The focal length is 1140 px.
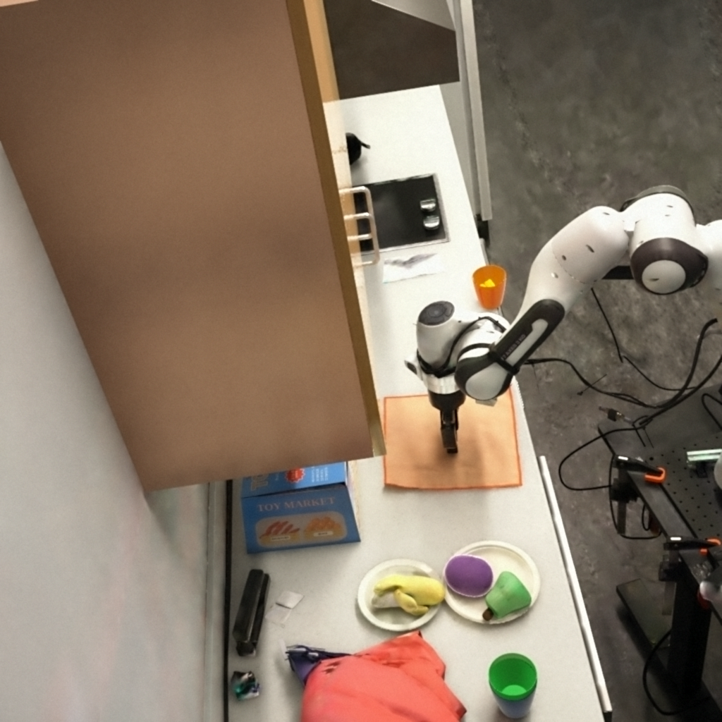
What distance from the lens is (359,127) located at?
3299mm

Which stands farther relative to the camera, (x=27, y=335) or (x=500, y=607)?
(x=500, y=607)

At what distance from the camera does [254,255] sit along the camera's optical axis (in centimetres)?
141.8

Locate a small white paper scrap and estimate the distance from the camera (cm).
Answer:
(278,613), 210.7 cm

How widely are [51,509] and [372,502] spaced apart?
108.0cm

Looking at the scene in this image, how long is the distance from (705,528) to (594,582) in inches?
34.73

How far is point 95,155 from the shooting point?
4.279 feet

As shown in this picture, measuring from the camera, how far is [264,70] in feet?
4.098

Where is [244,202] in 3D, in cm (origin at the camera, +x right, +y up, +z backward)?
(-13.9, 19.0, -136.3)

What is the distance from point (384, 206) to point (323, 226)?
63.58 inches

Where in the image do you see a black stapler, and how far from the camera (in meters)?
(258, 593), 2.103 meters

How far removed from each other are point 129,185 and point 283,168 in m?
0.182

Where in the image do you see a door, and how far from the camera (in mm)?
(338,203), 1375 mm

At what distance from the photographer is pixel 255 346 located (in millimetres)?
1519

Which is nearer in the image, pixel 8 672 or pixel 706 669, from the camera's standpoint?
pixel 8 672

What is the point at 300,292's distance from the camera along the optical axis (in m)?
1.463

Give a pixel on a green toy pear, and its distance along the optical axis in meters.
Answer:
[511, 591], 1.993 meters

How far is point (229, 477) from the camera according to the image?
66.49 inches

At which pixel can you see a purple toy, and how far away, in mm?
(474,578), 2035 mm

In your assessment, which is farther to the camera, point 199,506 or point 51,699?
point 199,506

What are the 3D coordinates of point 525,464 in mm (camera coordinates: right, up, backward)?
(330, -208, -2285)

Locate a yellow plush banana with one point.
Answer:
(412, 593)

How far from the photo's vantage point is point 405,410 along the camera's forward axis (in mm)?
2441
